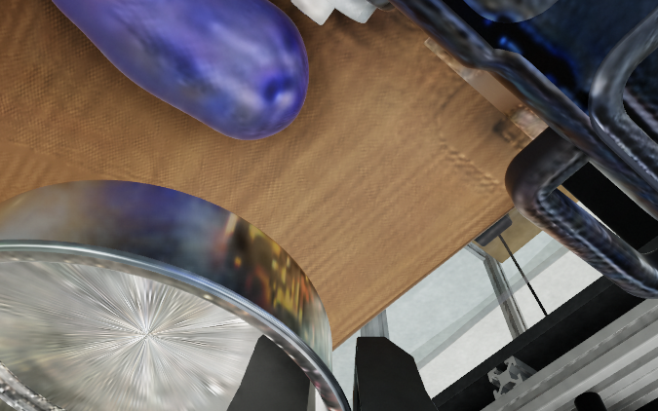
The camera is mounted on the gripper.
[INFO] estimated depth of point (x=290, y=333): 8.5 cm
[INFO] point (x=351, y=59) range from camera: 17.0 cm
[INFO] point (x=597, y=372) observed depth: 25.5 cm
